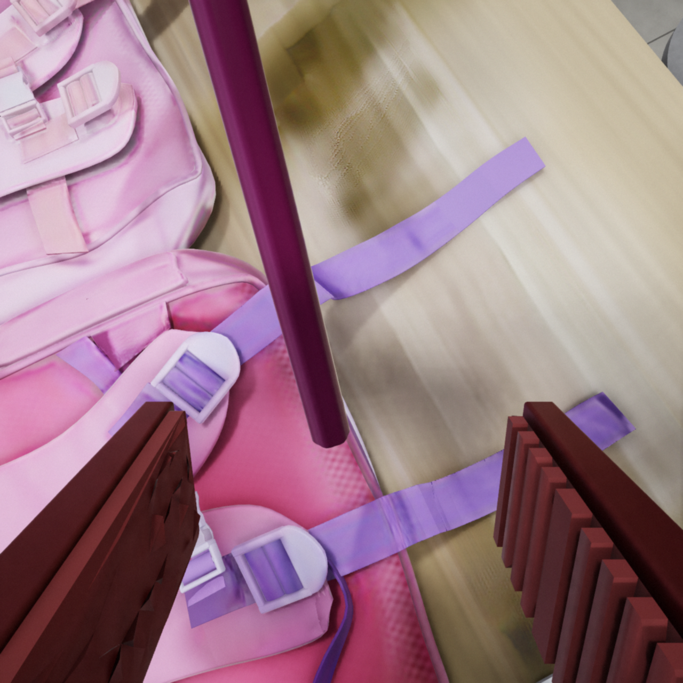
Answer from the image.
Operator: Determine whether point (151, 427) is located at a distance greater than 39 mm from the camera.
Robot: Yes
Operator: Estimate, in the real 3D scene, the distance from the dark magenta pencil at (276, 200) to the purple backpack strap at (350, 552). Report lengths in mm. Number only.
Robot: 193
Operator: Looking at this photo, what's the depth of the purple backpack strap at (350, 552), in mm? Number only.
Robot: 233
